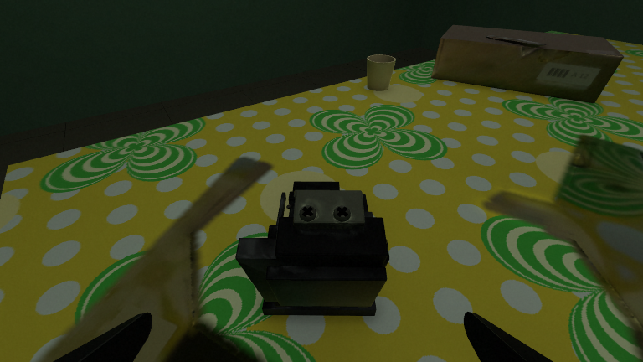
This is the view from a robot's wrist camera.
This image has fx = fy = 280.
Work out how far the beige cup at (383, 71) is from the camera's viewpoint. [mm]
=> 479 mm
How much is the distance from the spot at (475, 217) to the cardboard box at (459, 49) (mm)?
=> 381 mm
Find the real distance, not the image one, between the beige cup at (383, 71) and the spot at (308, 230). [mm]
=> 447 mm
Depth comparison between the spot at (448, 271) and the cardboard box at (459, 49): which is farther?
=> The cardboard box at (459, 49)
